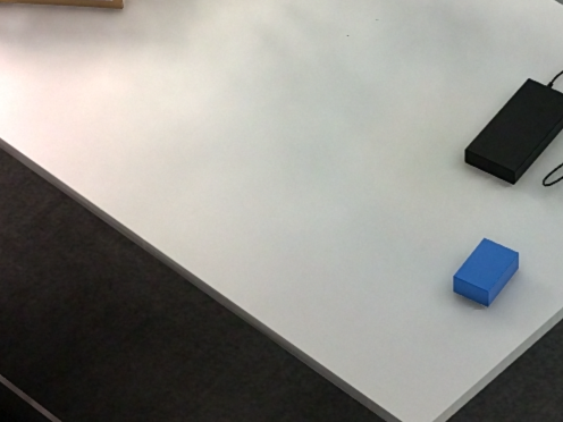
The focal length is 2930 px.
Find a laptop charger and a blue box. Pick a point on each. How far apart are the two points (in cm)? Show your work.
Laptop charger: at (548, 109), depth ≈ 447.5 cm
Blue box: at (492, 267), depth ≈ 424.2 cm
Gap in the image plane ≈ 24.9 cm
Depth gap = 447.5 - 424.2 = 23.3 cm
Straight-line distance = √(gap in the image plane² + depth gap²) = √(24.9² + 23.3²) = 34.1 cm
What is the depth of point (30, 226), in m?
5.374
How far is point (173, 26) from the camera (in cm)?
465.2
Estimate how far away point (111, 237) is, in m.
5.354
